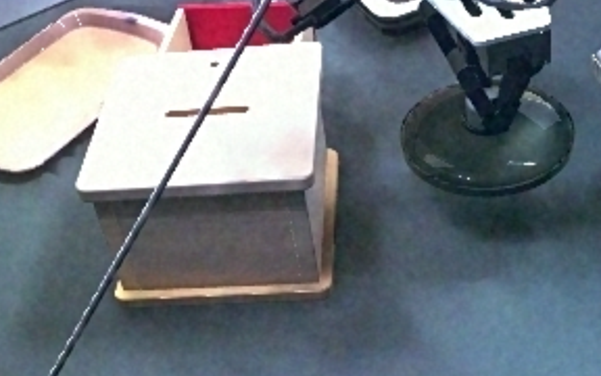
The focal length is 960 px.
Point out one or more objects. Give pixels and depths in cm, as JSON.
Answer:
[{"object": "rectangular tray", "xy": [1, 132], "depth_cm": 83.0}]

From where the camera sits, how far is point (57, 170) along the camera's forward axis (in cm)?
78.4

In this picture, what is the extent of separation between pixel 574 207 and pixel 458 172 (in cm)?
11.5

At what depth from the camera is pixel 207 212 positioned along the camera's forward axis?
1.973 feet

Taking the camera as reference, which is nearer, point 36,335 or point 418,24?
point 36,335

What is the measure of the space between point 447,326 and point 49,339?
0.265 m

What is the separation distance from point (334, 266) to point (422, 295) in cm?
6.6

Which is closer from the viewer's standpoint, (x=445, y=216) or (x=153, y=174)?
(x=153, y=174)

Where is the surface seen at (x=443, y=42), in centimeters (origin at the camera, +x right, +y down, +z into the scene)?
(9.2, -9.3, 61.7)

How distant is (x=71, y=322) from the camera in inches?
25.81

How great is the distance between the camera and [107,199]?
59.1cm

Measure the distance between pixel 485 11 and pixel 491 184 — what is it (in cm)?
12.5

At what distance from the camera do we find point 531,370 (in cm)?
58.0

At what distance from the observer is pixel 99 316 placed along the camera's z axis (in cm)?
65.7

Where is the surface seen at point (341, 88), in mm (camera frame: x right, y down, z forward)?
(35, -84, 817)

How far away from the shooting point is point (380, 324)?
62.0 cm

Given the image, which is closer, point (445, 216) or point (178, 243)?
point (178, 243)

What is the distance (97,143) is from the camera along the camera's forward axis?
2.038 feet
